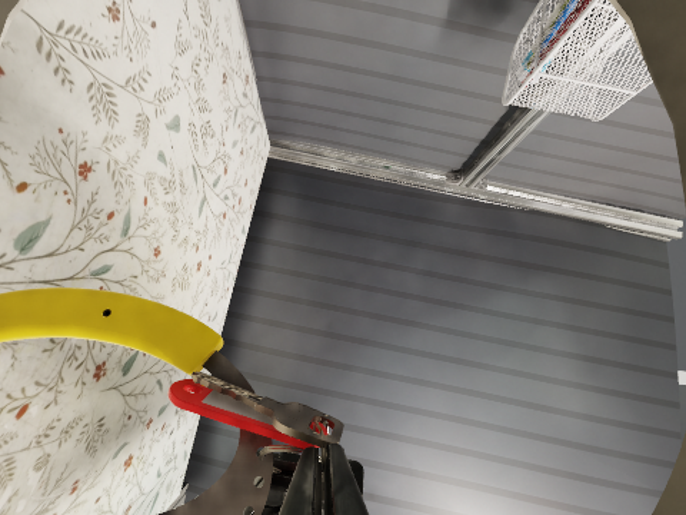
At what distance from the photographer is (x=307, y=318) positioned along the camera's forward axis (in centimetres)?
74.5

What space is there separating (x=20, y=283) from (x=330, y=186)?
665mm

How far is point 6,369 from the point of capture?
0.691ft

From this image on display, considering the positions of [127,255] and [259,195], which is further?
[259,195]

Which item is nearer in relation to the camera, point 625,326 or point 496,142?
point 496,142

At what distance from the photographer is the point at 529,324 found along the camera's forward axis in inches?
30.32

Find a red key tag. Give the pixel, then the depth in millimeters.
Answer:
(256,419), 100 millimeters

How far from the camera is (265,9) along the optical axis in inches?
19.47

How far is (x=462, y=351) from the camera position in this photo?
75.0cm

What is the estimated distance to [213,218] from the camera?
51.7 cm

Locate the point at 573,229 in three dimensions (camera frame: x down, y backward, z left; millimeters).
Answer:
(-63, -832, -518)

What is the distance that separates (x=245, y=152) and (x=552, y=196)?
26.56 inches

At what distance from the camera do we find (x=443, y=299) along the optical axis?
0.775 metres

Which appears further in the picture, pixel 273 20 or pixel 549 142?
pixel 549 142

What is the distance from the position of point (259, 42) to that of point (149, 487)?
675 millimetres

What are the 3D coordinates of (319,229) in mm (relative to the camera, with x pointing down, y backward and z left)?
(-63, -797, 56)

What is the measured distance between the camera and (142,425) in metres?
0.415

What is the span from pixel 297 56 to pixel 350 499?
2.070 ft

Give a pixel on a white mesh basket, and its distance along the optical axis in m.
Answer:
(575, 26), 0.313 m
